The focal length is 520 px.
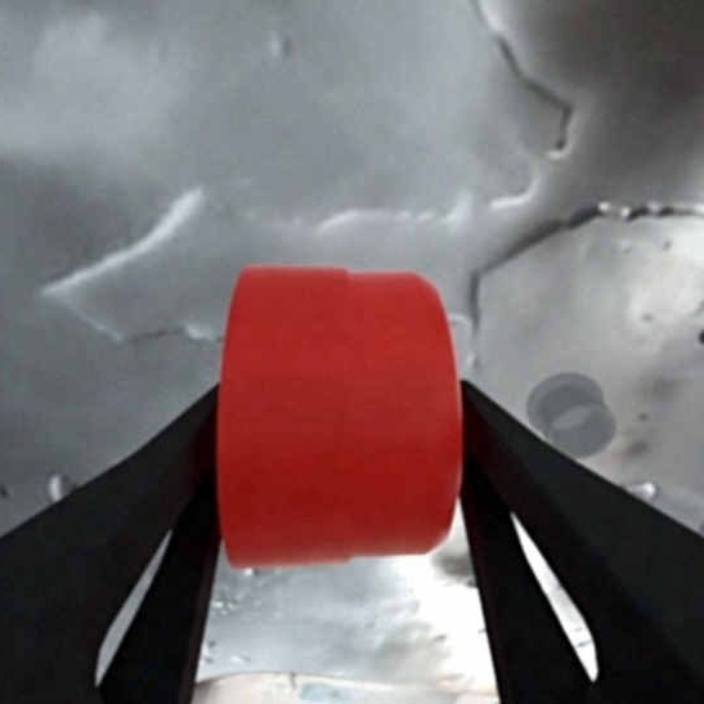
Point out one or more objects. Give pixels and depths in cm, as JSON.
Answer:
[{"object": "red short cylinder", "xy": [315, 438], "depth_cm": 8.6}, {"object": "small grey cap", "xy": [577, 403], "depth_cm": 14.5}]

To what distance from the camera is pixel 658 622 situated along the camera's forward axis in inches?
2.01

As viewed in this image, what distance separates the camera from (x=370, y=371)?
0.289 ft

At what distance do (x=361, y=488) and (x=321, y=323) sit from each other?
2.8 centimetres

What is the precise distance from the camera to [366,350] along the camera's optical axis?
8.9cm

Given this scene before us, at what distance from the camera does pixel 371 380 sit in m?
0.09

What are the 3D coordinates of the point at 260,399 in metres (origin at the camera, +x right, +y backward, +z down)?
(-0.014, -0.086, 0.004)

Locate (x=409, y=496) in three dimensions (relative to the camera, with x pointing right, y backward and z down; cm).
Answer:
(1.0, -9.1, 2.0)

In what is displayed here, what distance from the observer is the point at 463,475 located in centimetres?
11.0

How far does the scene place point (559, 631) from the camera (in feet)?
0.31

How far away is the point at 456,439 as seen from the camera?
90 mm

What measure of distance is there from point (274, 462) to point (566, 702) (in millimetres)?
58

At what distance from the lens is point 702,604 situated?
0.174 feet
